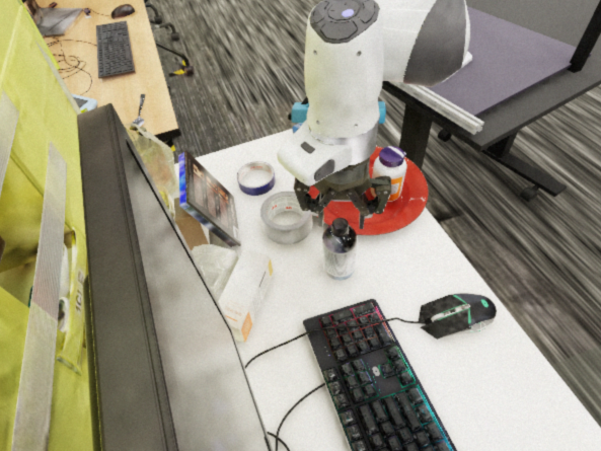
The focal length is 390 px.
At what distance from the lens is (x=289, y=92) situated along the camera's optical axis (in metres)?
2.365

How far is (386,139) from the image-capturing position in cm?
205.2

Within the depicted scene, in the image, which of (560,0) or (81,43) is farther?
(81,43)

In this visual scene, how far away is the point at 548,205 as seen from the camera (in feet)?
5.721

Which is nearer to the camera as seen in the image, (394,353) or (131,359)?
(131,359)

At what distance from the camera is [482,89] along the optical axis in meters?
1.021

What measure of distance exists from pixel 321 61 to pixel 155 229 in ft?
0.797

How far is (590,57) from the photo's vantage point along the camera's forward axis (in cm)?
110.0

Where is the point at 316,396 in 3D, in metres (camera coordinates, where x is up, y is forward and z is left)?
(-0.259, 0.627, -0.020)

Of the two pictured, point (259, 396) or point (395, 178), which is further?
point (395, 178)

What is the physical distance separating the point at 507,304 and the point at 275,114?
148.5cm

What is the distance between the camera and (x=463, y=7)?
43.0cm

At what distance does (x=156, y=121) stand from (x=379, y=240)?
30.08 inches

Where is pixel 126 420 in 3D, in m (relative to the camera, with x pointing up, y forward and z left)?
(-0.068, 0.138, 0.062)

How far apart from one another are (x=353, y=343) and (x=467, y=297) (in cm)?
20.3

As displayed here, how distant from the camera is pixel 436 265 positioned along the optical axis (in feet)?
2.479

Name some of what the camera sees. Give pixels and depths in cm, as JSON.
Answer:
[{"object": "thin rectangular case", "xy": [217, 202], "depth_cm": 77.8}, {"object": "black mouse", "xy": [465, 313], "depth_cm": 66.3}, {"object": "black keyboard", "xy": [380, 392], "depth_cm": 60.6}, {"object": "black monitor", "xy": [145, 346], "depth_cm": 15.4}, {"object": "grey duct tape roll", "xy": [289, 237], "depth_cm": 77.7}]

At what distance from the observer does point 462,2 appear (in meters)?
0.431
